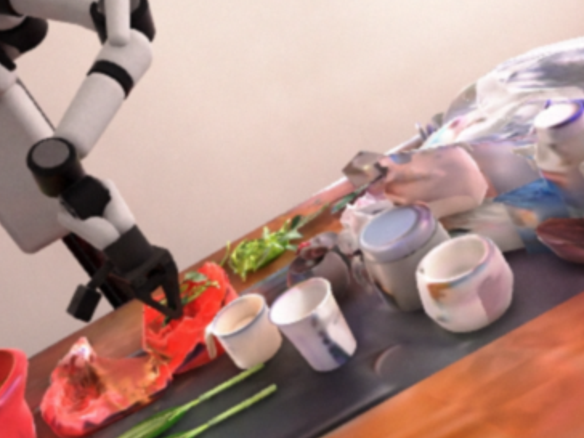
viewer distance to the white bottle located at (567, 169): 739 mm
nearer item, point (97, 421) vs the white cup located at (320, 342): The white cup located at (320, 342)
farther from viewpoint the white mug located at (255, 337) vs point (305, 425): The white mug located at (255, 337)
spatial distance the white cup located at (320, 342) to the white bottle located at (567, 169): 321 mm
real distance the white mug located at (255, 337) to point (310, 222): 333 mm
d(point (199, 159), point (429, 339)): 2101 mm
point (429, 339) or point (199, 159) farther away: Point (199, 159)
